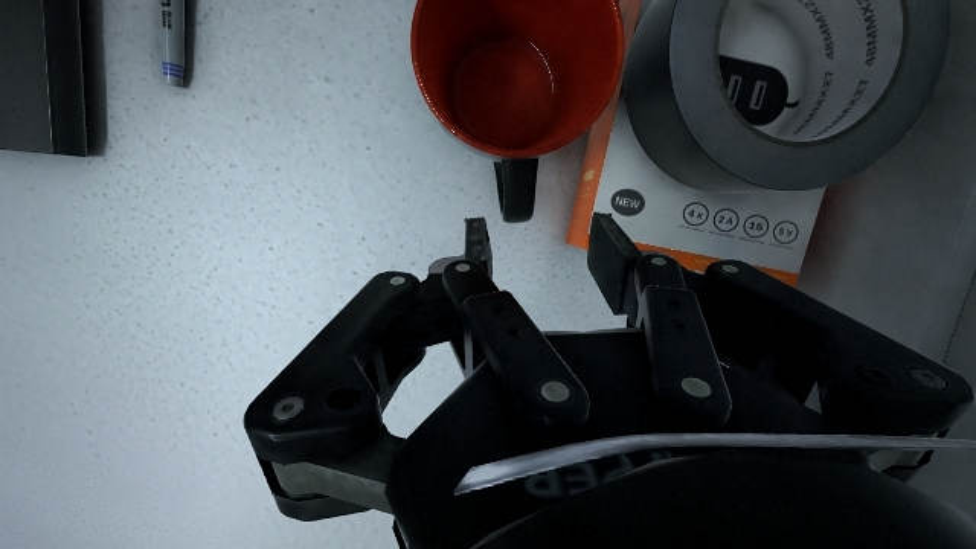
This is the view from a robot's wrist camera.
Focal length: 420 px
| the marker seen at [168, 9] depth along approach from the jaw tips | 12.5cm |
| point [80, 420] depth along approach from the jaw tips | 5.3cm |
| point [80, 226] depth along approach from the jaw tips | 9.6cm |
| point [426, 159] depth along approach from the jaw tips | 10.9cm |
| hand lateral shift for the marker seen at [168, 9] | left by 18.7cm |
